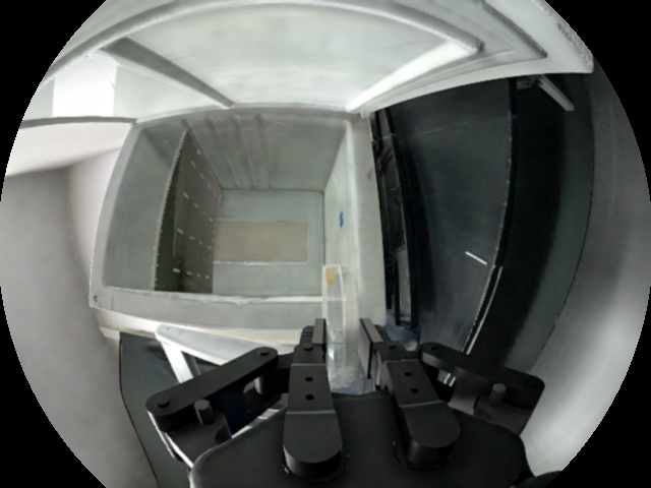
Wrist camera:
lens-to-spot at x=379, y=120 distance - 332mm
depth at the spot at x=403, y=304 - 252mm
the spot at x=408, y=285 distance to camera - 243mm
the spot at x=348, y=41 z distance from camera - 87mm
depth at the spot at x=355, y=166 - 300mm
